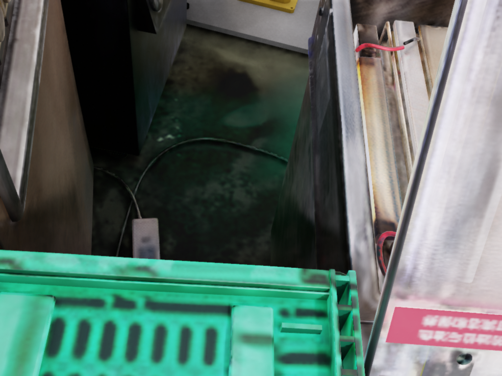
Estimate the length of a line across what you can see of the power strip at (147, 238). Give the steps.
Physical span ≈ 5.1 cm
Endpoints: (132, 239), (159, 238)
Apparent span = √((159 - 132)² + (239 - 238)²) = 27 px
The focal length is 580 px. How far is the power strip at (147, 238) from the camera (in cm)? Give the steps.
Depth = focal length · physical span / apparent span = 580 · 5.1 / 27 = 109.6 cm
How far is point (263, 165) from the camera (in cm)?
129.3
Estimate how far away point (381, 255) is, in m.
0.490
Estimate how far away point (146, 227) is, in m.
1.126
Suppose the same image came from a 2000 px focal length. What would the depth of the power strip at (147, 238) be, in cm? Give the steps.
Depth = focal length · physical span / apparent span = 2000 · 5.1 / 27 = 377.8 cm
